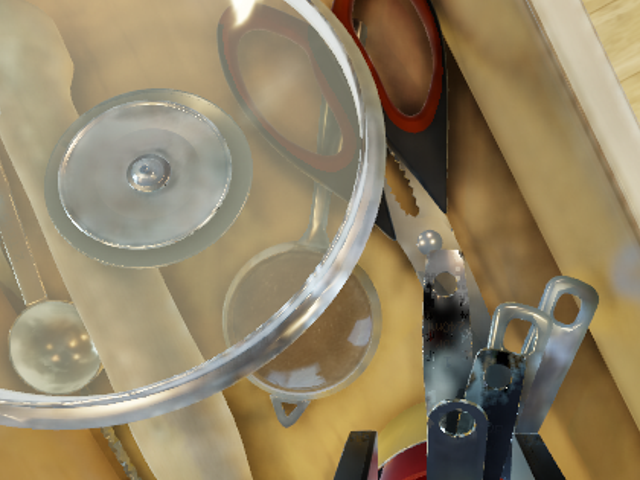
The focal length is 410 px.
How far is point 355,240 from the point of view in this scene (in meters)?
0.131

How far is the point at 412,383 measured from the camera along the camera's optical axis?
189 millimetres

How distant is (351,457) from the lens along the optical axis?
3.46 inches

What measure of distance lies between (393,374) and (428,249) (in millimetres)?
65

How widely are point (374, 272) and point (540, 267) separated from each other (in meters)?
0.079

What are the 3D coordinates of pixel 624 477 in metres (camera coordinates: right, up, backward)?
(0.150, -0.118, -0.163)

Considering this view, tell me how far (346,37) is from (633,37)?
820mm

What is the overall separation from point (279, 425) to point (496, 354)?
5.15 inches

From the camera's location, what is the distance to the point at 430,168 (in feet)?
0.564

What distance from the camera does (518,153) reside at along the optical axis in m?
0.151

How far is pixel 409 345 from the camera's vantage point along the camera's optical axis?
0.189 metres

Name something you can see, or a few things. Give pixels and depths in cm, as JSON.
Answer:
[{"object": "twisted metal rod", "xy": [122, 460], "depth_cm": 22.3}, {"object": "clear lid", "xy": [137, 104], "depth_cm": 17.7}]

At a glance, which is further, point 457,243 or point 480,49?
point 457,243

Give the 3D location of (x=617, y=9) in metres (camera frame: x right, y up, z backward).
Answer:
(0.552, 0.425, -0.666)

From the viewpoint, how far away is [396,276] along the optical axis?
0.189 metres

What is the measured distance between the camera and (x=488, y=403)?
117 millimetres
